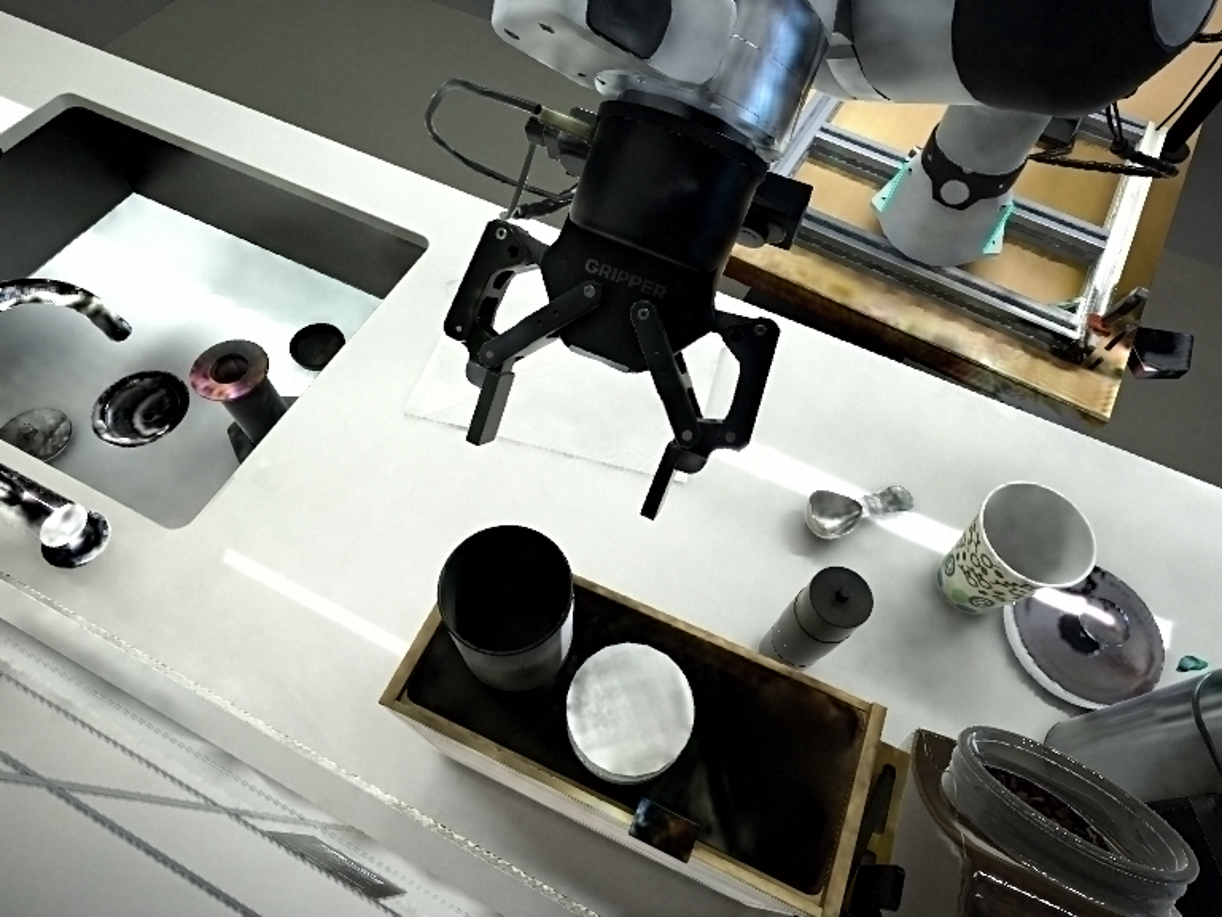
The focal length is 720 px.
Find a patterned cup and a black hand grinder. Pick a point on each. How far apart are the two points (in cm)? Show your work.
Patterned cup: at (985, 573), depth ≈ 56.3 cm
Black hand grinder: at (791, 636), depth ≈ 52.2 cm
Offset in the image plane ≈ 16.7 cm
Depth offset = 56.3 - 52.2 = 4.1 cm
Distance = √(offset in the image plane² + depth offset²) = √(16.7² + 4.1²) = 17.2 cm
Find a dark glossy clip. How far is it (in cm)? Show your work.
Position in the image: (654, 823)
Edge pixels: (634, 815), (693, 844)
Apparent size = √((693 - 634)² + (844 - 815)²) = 66 px
Real size ≈ 3.2 cm
Distance = focal length · real size / apparent size = 720 · 3.2 / 66 = 34.9 cm
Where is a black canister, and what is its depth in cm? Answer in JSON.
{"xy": [482, 583], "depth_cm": 39.9}
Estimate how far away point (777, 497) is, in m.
0.682
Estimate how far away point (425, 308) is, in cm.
77.5
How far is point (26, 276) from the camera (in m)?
0.979
